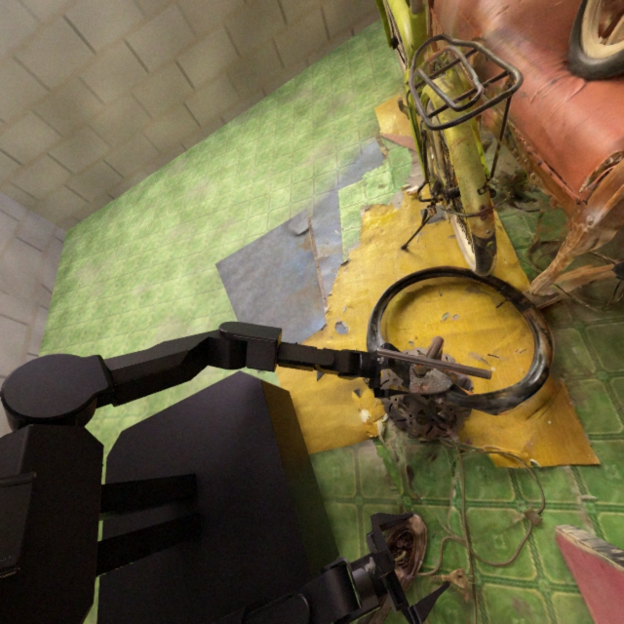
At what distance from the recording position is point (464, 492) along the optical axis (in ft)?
2.432

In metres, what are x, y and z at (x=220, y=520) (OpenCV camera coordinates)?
(-0.234, 0.534, 0.700)

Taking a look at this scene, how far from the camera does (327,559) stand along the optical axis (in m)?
0.682

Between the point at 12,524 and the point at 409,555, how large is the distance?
2.742 ft

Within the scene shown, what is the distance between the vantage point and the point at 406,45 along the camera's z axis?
0.833 metres

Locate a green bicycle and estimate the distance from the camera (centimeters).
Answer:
[442,126], 48.5 centimeters

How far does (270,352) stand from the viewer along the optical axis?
0.707 m

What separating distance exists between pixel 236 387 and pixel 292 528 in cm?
39.2

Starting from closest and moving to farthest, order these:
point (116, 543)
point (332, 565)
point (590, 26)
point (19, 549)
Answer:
point (19, 549) → point (332, 565) → point (116, 543) → point (590, 26)

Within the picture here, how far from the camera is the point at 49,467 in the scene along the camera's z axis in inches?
15.31

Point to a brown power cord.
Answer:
(453, 577)

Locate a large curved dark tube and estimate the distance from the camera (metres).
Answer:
(544, 349), 0.751 metres

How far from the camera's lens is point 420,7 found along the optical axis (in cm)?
63.8

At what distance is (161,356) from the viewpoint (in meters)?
0.584

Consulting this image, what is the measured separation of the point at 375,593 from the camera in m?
0.443

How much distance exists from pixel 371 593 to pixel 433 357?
451 millimetres

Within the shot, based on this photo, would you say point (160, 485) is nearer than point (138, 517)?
Yes

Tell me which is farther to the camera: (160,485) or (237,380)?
(237,380)

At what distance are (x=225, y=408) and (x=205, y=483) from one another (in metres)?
0.199

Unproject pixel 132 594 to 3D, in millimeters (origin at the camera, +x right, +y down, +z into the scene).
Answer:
(-461, 724, 700)
